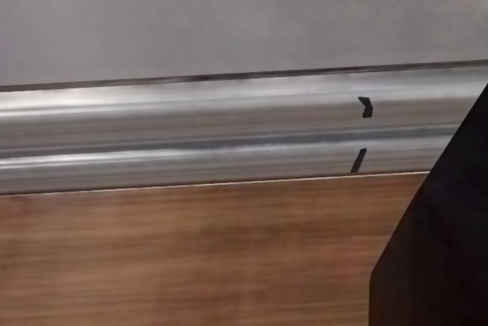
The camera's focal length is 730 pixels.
Seen from the wrist camera, the point at (x=158, y=284) is offset from the fingertips by 3 millimetres to the right.
In this image, the depth of the point at (x=158, y=284) is roughly 203 millimetres.
